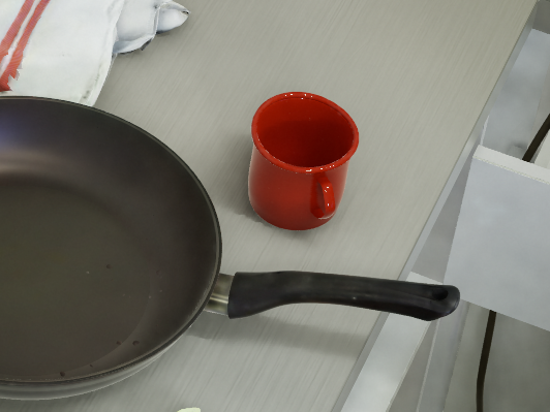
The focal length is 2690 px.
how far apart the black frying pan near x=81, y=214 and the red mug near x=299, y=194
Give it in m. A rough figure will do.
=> 0.2 metres
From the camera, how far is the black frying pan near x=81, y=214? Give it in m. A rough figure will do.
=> 2.2 metres
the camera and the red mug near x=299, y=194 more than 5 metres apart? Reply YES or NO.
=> NO
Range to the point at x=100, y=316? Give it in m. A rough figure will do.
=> 2.2 metres
